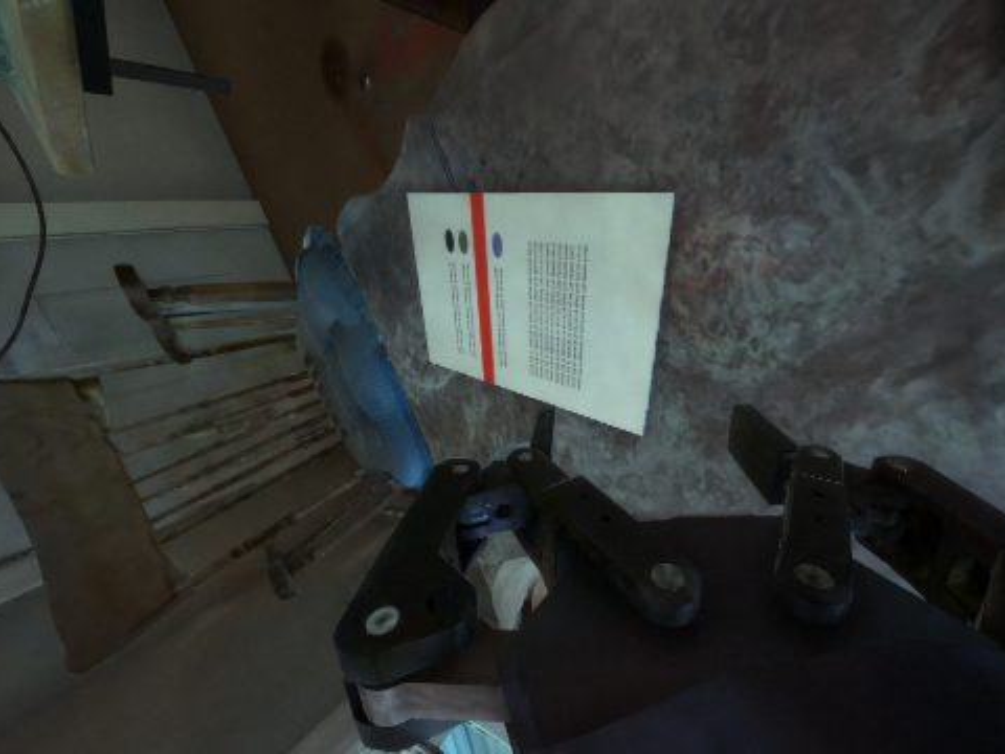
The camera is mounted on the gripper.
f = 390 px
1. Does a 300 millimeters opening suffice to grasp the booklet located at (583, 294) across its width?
yes
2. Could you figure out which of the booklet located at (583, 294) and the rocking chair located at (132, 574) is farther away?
the rocking chair
